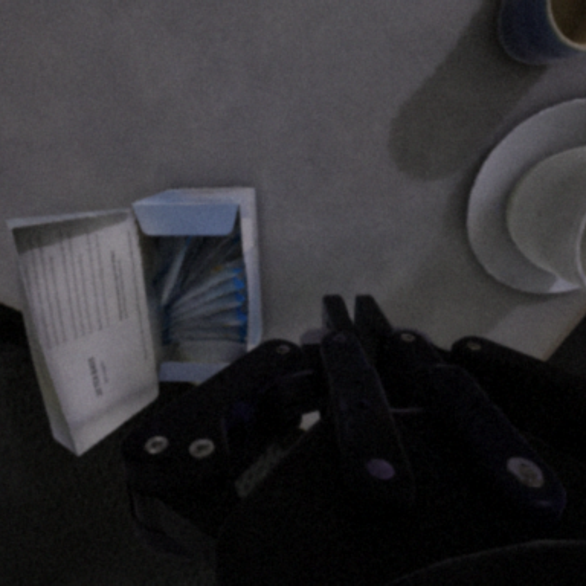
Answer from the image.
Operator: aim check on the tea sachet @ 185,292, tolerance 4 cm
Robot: No.
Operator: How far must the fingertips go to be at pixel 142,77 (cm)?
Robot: 24.2 cm away.
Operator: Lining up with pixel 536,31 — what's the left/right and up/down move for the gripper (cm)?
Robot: 11.9 cm right and 12.4 cm up, roughly.
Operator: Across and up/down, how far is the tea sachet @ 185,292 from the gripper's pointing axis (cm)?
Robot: Shift 8.9 cm left and 2.8 cm down.
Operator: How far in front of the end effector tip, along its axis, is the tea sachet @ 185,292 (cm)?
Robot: I'd say 9.7 cm.
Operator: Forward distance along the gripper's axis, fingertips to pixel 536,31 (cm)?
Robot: 10.8 cm forward.
